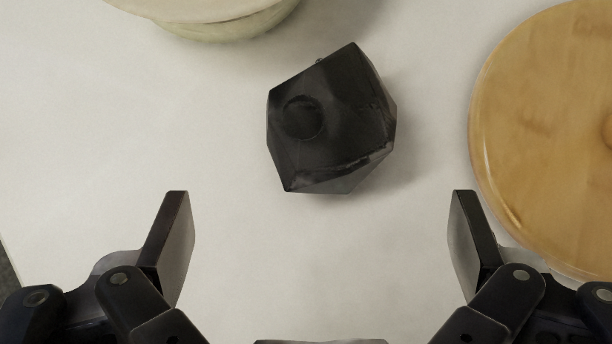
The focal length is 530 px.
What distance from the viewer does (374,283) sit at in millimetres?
282

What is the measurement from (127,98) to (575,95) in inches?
9.84

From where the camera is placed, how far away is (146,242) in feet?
0.490

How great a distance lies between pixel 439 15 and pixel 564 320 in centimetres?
22.5

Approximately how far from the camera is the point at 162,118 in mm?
302

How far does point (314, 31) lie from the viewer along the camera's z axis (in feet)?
1.015

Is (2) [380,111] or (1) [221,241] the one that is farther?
(1) [221,241]

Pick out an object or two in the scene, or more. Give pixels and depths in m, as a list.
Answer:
- black faceted block (351, 118): 0.245 m

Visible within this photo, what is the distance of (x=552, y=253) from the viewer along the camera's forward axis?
270mm

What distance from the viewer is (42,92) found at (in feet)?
1.004

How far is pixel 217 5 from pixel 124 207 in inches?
4.81

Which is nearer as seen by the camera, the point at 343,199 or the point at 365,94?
the point at 365,94

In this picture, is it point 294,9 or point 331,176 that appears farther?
point 294,9

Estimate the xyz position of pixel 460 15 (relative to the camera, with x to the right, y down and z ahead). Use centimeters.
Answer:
(9.2, -9.3, 30.9)

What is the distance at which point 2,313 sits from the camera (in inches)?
4.94

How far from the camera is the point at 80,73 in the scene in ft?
1.009

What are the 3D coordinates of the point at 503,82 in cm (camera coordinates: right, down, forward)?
(10.8, -4.9, 28.6)

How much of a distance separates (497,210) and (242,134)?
0.145 metres
